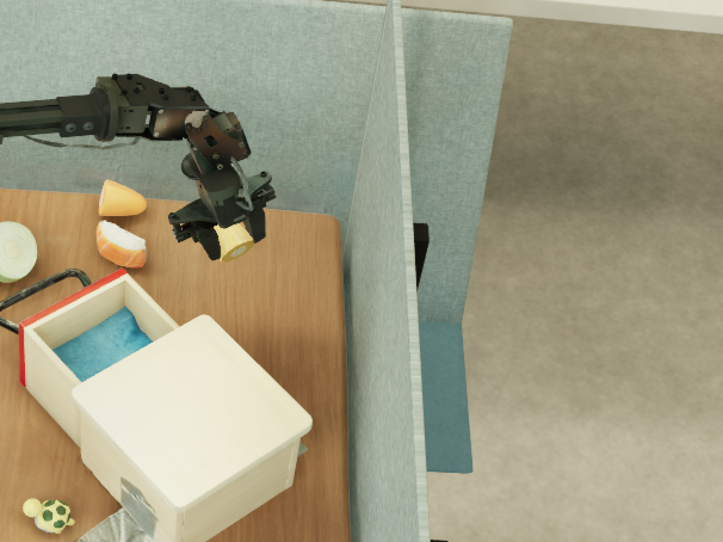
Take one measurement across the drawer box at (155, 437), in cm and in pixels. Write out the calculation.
Real span ≈ 17.0 cm
Endpoints: (109, 366), (218, 532)
Apparent span = sqrt((218 - 109)^2 + (532 - 366)^2) = 199 px
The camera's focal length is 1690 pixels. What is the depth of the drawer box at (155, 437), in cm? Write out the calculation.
Depth = focal length * real span / apparent span = 1690 * 17.0 / 199 = 144.4 cm
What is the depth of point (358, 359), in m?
1.577
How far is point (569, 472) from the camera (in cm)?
237.3
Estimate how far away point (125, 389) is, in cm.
141.5
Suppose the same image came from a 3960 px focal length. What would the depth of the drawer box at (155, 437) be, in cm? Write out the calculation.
Depth = focal length * real span / apparent span = 3960 * 17.0 / 199 = 338.3 cm
